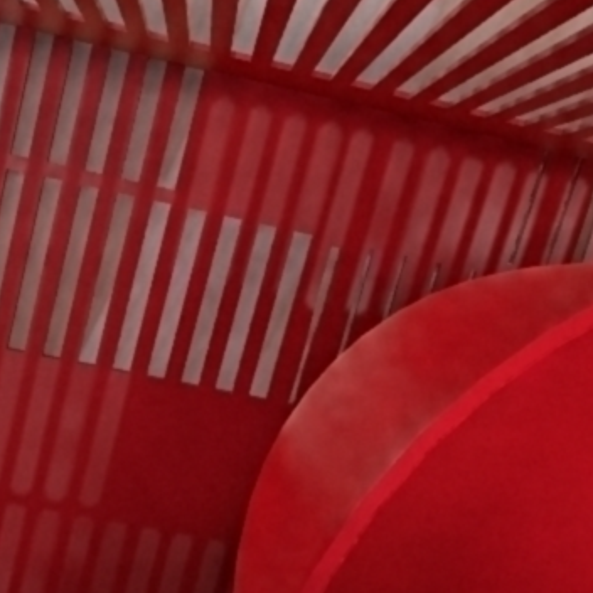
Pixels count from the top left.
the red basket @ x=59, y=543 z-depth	14.4 centimetres
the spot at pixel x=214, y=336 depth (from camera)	13.6 centimetres
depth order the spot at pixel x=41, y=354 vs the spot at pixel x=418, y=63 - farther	the spot at pixel x=41, y=354
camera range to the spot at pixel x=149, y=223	13.1 centimetres
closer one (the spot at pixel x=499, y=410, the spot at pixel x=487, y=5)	the spot at pixel x=487, y=5
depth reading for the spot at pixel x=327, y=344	14.0 centimetres
